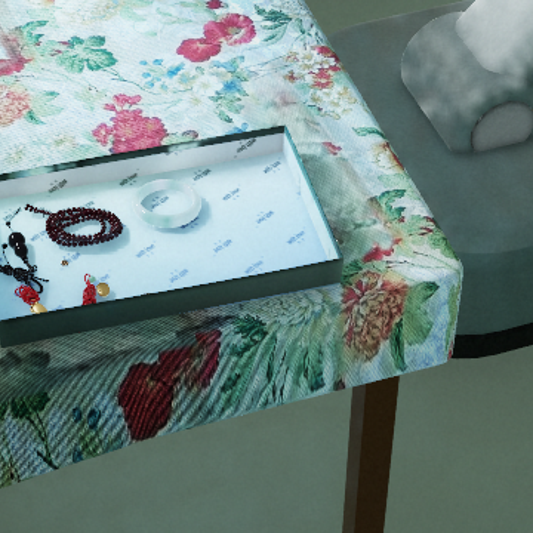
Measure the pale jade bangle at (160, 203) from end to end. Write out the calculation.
Actual size ≈ 7.2 cm
Opposite edges: (131, 203), (201, 203)
Apparent size = 201 - 131 = 70 px
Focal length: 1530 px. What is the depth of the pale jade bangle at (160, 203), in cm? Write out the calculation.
Distance = focal length × actual size / apparent size = 1530 × 7.2 / 70 = 157.4 cm
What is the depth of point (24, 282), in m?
1.511
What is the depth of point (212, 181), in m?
1.623
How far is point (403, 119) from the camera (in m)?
2.242
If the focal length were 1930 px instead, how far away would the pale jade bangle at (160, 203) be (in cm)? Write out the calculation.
Distance = focal length × actual size / apparent size = 1930 × 7.2 / 70 = 198.5 cm
